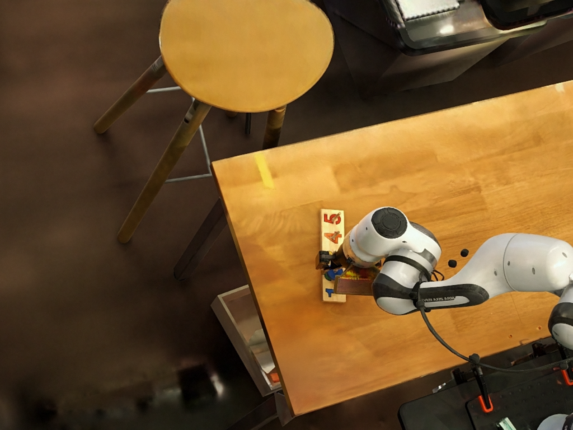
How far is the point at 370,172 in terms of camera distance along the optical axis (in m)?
2.833

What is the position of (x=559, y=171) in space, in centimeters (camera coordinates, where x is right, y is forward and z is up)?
(67.3, 297.4, 10.8)

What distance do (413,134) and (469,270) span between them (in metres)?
0.683

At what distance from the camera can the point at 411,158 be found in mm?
2874

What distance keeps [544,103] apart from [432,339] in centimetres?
70.4

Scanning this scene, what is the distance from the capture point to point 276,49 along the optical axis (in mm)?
2836

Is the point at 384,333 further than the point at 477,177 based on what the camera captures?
No

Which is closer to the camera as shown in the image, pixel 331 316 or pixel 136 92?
pixel 331 316

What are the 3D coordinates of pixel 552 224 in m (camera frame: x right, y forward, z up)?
(0.643, 2.920, -0.022)

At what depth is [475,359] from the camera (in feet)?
7.391

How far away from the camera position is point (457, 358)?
8.993ft

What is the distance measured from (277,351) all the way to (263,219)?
302 mm

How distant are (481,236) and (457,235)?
0.202 feet

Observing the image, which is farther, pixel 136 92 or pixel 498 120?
pixel 136 92

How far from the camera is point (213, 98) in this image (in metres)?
2.746

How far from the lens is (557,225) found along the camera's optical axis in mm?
2923

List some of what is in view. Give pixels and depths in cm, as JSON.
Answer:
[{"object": "stool", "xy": [256, 65], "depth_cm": 281.5}]

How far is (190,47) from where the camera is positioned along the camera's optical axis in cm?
276.9
